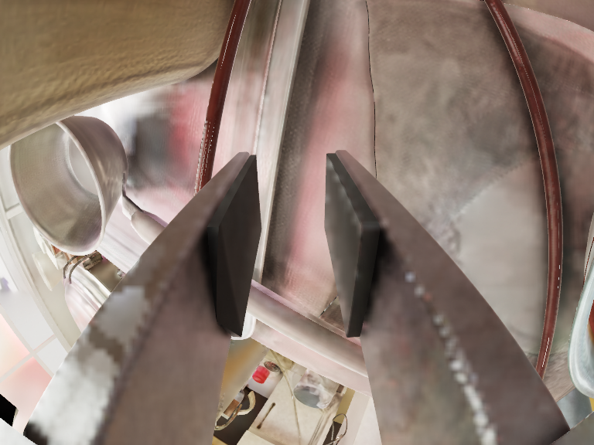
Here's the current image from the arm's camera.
- Can you tell if the surface at <32, 188> is more than 7.2 cm away from the camera? Return a boolean.
- true
- Along the viewing direction, how far away is the long handled steel ladle near <63, 161>? Round it.
- 20 cm
- how far is it the long handled steel ladle near <63, 161> to the long chopstick near <545, 145>
Round it.
- 36 cm
- What's the as-the-crow-flies distance from the surface at <270, 134> to the surface at <124, 52>? Round it.
- 8 cm
- Need the farther of the surface at <481, 198> and the surface at <274, 341> from the camera.
- the surface at <274, 341>
- Figure out whether the surface at <270, 134> or the long chopstick near <545, 145> is nearer the camera.
- the long chopstick near <545, 145>
- From the viewpoint of this shot, is the surface at <120, 63> under 20 cm away? Return a boolean.
- true
- Straight-line distance, the surface at <506, 35> to the surface at <481, 198>? Round it.
- 7 cm
